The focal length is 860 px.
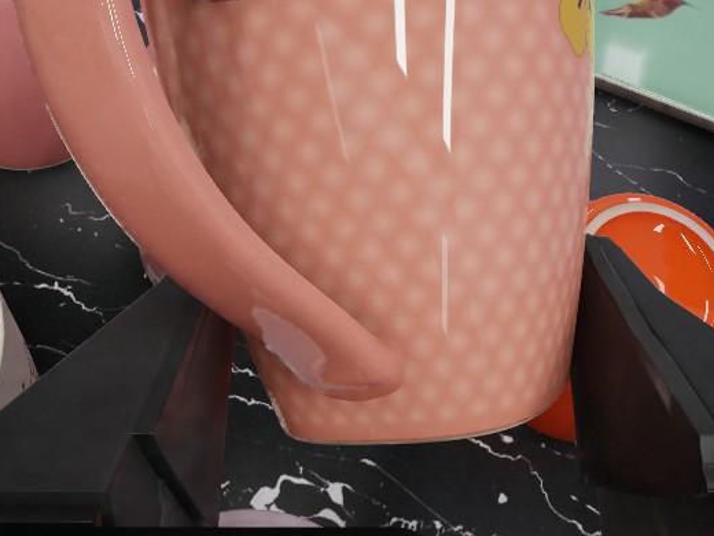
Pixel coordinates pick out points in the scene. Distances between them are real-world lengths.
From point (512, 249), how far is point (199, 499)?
65 mm

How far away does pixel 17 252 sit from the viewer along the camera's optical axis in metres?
0.382

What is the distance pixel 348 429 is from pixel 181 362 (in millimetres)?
32

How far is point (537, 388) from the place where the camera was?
0.460 ft

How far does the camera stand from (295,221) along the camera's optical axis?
131 millimetres

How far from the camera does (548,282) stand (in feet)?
0.450

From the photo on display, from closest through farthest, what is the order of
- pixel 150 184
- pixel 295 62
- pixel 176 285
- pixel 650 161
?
1. pixel 150 184
2. pixel 295 62
3. pixel 176 285
4. pixel 650 161

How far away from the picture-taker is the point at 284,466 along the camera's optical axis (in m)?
0.366

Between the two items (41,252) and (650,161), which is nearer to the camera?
(41,252)

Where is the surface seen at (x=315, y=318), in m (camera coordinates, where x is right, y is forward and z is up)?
(-0.006, 0.116, -0.007)

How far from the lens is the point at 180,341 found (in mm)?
130

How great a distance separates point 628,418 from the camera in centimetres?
13.6

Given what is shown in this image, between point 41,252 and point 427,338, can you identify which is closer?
point 427,338

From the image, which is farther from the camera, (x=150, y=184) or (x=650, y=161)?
(x=650, y=161)

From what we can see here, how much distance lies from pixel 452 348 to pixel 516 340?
0.036 feet

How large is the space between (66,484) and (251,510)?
0.599 feet

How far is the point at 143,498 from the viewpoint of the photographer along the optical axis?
4.55 inches

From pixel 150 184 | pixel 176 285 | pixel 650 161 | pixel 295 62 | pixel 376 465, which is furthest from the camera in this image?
pixel 650 161

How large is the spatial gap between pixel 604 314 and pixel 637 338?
0.015m

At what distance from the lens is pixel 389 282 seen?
129mm

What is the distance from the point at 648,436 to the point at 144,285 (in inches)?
11.60

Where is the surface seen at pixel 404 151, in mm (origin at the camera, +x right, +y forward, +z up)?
(7, 124, 17)

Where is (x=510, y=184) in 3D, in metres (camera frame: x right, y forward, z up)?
(0.023, 0.128, 0.012)
